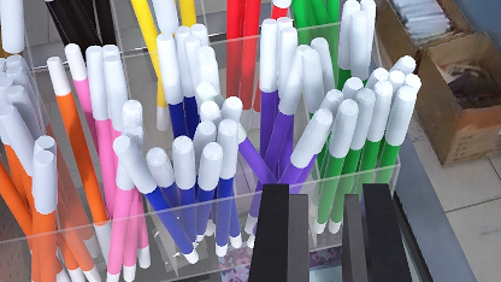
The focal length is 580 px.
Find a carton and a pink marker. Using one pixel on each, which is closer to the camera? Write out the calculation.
Carton: pixel (457, 112), depth ≈ 149.8 cm
Pink marker: pixel (83, 93), depth ≈ 29.5 cm
Compare the depths: 29.5 < 149.8
Answer: pink marker
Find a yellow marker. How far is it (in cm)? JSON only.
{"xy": [184, 3], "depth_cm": 32.1}
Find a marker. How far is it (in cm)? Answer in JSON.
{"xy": [10, 15], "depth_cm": 26.1}
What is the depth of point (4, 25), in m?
0.266
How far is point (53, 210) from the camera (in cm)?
27.3
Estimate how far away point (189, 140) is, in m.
0.247
